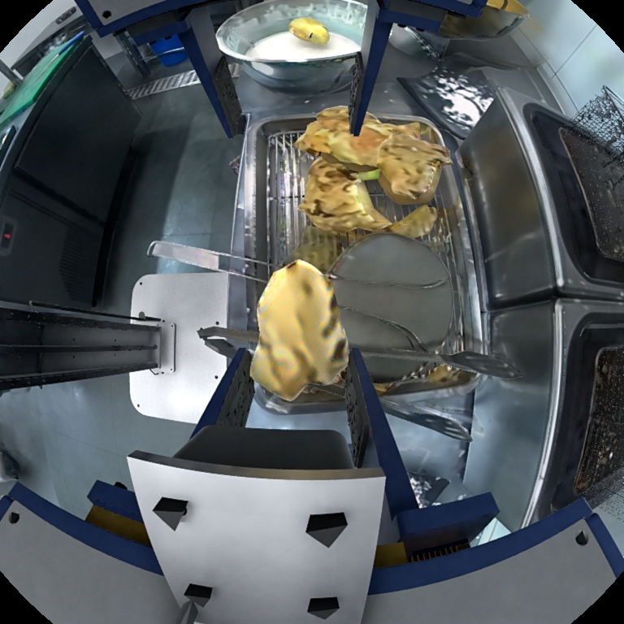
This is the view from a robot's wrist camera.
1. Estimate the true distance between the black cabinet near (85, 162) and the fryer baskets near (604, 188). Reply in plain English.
Somewhere around 62.6 inches.
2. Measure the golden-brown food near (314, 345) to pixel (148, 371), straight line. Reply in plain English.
The distance is about 37.9 inches.
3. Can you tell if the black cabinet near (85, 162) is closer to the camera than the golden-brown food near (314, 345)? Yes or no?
No
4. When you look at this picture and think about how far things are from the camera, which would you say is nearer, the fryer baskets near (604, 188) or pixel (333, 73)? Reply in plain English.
The fryer baskets near (604, 188), I think.
